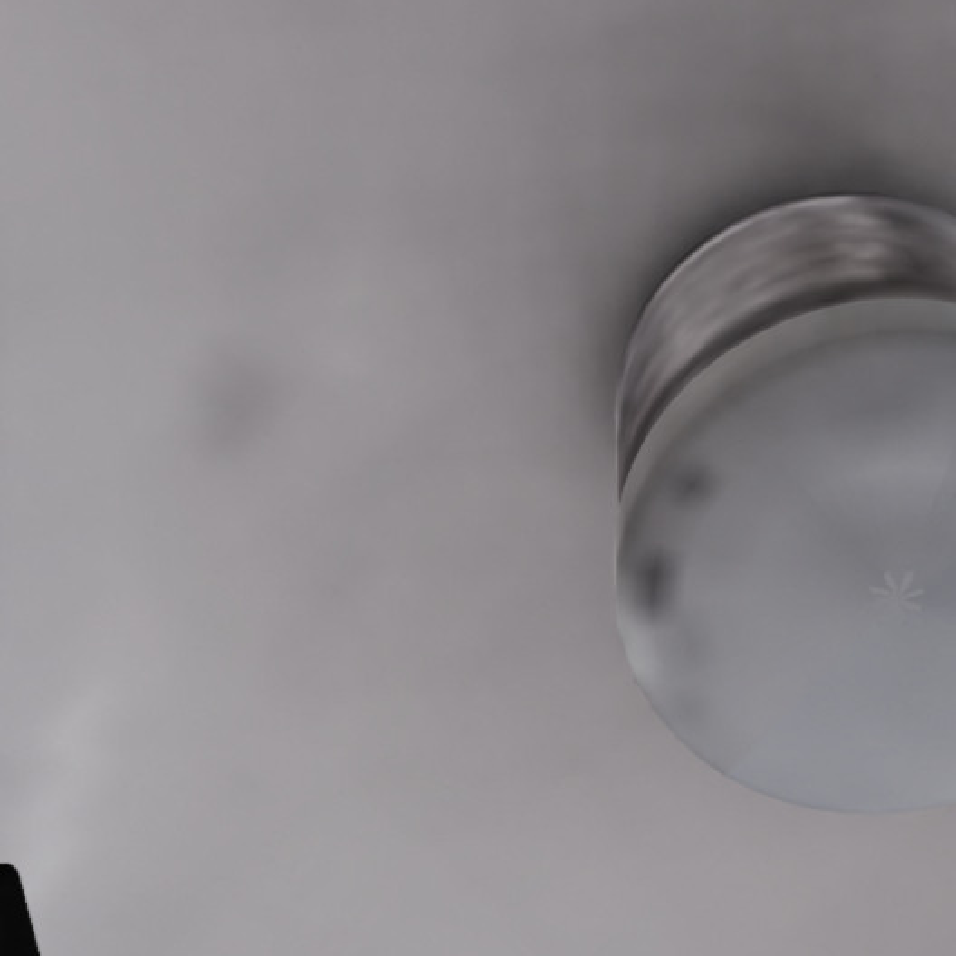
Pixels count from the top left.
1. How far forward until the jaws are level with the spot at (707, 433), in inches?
It's 2.4 in.
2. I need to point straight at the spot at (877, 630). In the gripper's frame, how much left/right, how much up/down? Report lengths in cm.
Move the gripper 2.8 cm right and 1.8 cm down.
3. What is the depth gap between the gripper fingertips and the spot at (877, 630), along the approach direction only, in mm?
Roughly 61 mm.
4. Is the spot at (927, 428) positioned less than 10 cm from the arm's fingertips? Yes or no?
Yes.
